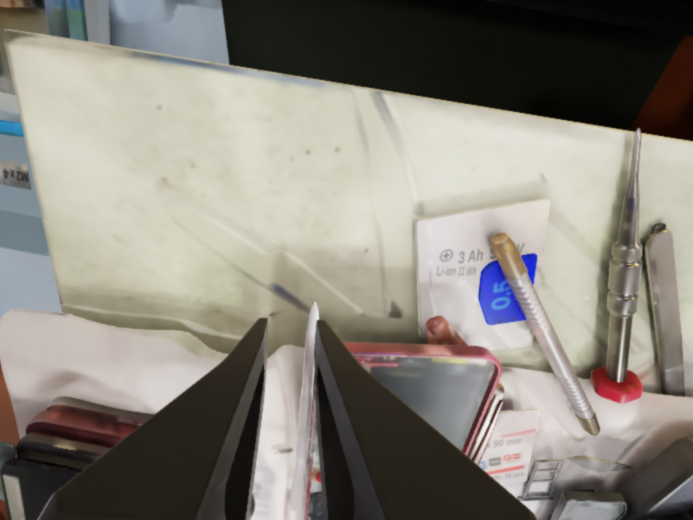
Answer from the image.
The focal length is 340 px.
[request] Please tell me whether pixel (170, 299) or the flat silver tweezers seen at (665, 294) is farther from the camera. Answer in a sentence.
[reply] The flat silver tweezers seen at (665, 294) are the farther one.
[request] Camera distance of the white flat battery seen at (448, 252)? Tell me briefly.
[reply] Around 14.9 cm.
[request] Along the viewing direction, how far away is pixel (196, 139)? Tell me briefly.
[reply] Depth: 11.4 cm.
